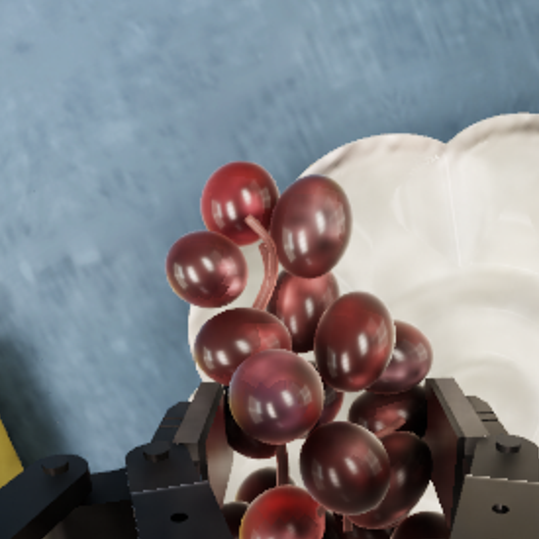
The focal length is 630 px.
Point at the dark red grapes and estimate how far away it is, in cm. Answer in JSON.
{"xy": [263, 343], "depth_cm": 13.1}
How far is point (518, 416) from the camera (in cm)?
17.6
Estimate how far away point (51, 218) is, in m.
0.190
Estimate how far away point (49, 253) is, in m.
0.193
